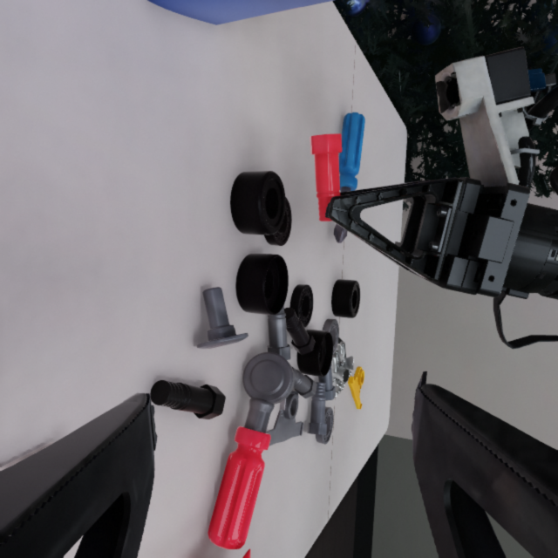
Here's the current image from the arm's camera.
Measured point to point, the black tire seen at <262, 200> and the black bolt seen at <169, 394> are 5.5 inches apart.
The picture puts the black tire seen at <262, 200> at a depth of 12.7 inches.
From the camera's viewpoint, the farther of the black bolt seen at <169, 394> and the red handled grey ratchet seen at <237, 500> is the red handled grey ratchet.
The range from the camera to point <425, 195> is 11.7 inches.
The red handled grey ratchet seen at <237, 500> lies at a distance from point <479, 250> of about 8.8 inches.
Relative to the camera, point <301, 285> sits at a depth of 17.8 inches.
